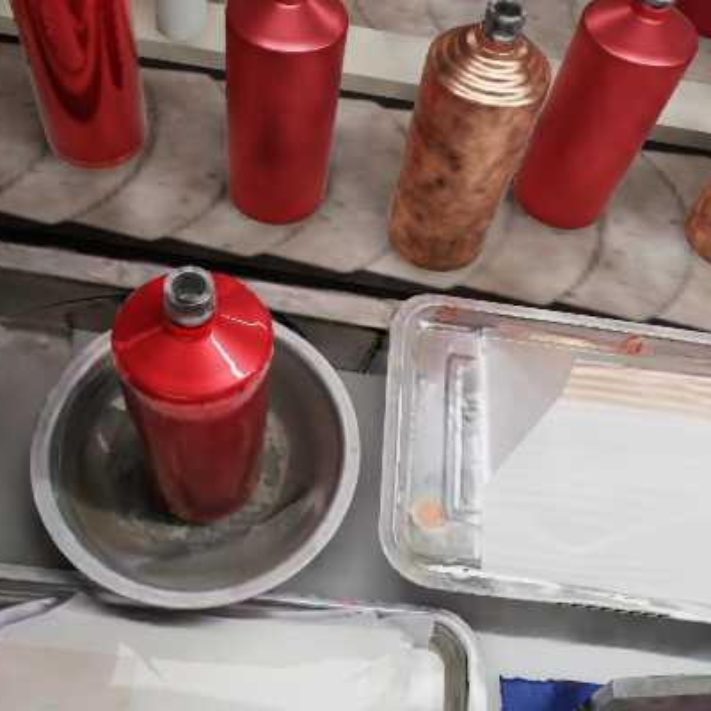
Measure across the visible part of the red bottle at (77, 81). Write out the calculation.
Actual span ≈ 7.8 cm
Edge pixels: (33, 87), (140, 75)
Span in pixels = √((140 - 33)² + (87 - 75)²) = 108 px
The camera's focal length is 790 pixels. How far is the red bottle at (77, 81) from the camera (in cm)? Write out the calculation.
Depth = focal length · actual span / span in pixels = 790 · 7.8 / 108 = 57.1 cm
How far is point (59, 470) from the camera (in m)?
0.504
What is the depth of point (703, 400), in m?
0.550
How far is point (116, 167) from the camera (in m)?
0.642
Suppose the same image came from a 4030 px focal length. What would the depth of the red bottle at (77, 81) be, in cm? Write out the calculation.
Depth = focal length · actual span / span in pixels = 4030 · 7.8 / 108 = 291.1 cm
